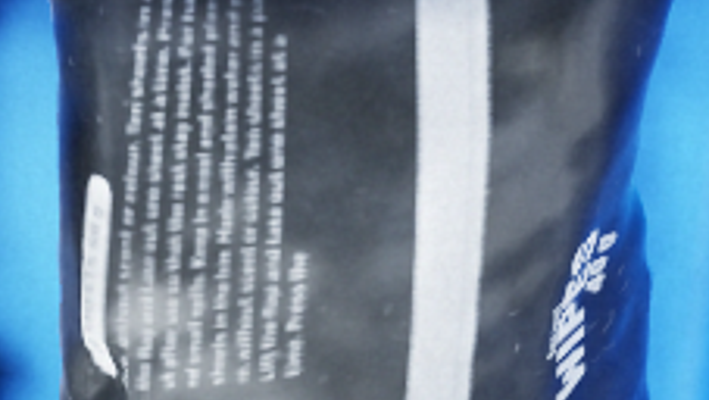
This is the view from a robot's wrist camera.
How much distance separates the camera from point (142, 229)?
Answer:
The depth is 13.4 cm.
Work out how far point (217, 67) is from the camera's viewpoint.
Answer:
The depth is 13.2 cm.
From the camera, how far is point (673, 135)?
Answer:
It's 17.4 cm away.
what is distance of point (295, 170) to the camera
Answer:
Roughly 13.5 cm from the viewpoint.
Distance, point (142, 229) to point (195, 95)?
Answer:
I'd say 1.5 cm.
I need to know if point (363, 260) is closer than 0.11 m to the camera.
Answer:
Nope
